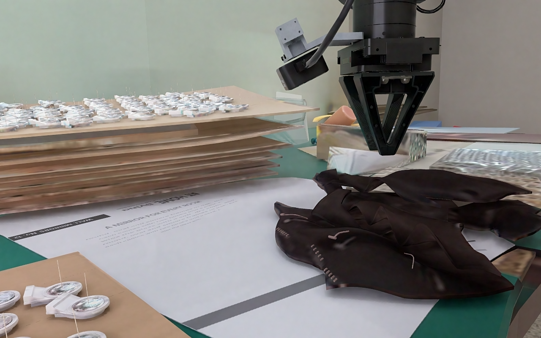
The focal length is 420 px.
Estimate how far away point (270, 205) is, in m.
0.436
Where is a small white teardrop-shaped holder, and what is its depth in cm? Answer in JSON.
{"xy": [95, 307], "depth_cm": 21.7}
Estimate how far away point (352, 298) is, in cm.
22.9
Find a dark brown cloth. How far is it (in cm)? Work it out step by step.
Pixel: (347, 223)
Edges: (275, 233), (532, 234)
Apparent size = √((532 - 275)² + (234 - 233)²) = 257 px
True size ≈ 18.5 cm
Distance = focal length × true size / apparent size = 420 × 18.5 / 257 = 30.2 cm
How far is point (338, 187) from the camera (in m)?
0.394
